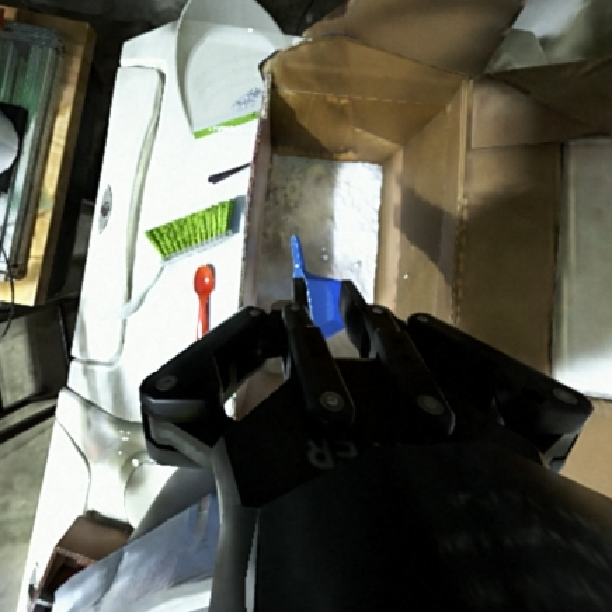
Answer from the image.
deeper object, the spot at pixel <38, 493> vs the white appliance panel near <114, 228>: the spot at pixel <38, 493>
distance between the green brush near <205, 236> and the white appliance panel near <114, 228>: 7.5 in
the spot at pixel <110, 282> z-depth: 17.9 in
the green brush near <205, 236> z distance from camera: 15.9 in
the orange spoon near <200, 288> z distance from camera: 17.5 in
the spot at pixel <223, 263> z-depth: 17.5 in
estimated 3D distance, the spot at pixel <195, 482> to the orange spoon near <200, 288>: 10.2 in
